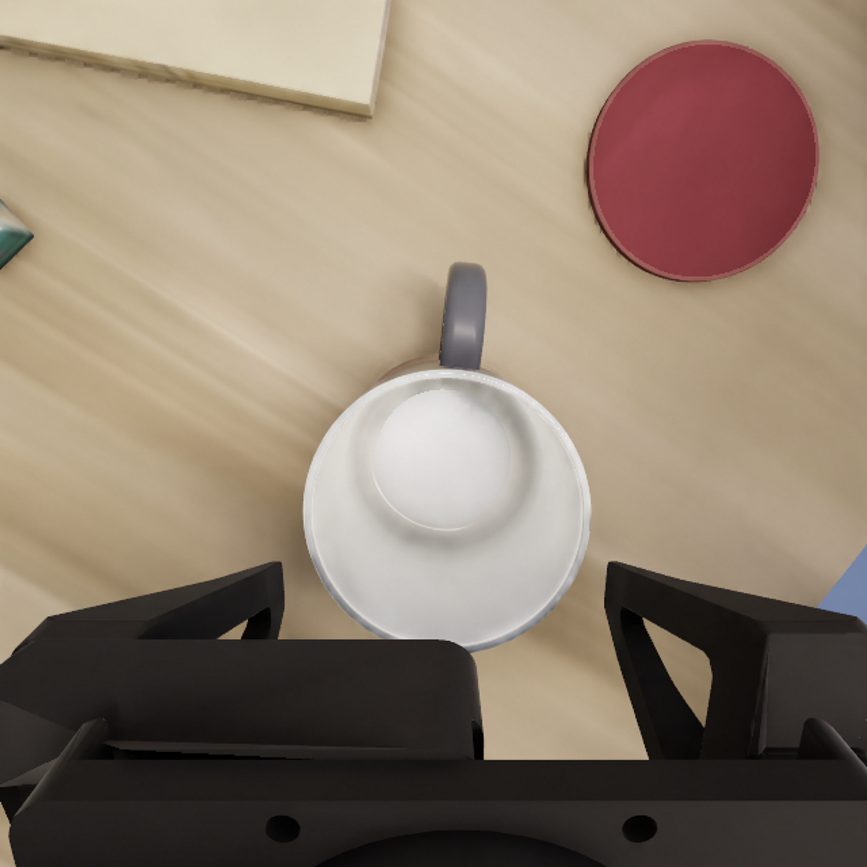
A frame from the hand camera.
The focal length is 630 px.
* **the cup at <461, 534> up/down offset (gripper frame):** down: 2.5 centimetres
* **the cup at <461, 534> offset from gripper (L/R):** right: 0.8 centimetres
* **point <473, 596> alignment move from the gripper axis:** right: 1.0 centimetres, down: 2.3 centimetres
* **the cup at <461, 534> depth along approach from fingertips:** 8.1 centimetres
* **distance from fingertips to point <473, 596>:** 3.9 centimetres
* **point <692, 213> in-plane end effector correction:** right: 10.2 centimetres, up: 10.1 centimetres
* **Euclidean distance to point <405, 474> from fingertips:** 8.6 centimetres
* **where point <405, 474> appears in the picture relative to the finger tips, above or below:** above
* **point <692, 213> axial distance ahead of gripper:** 11.6 centimetres
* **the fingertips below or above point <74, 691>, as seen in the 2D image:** above
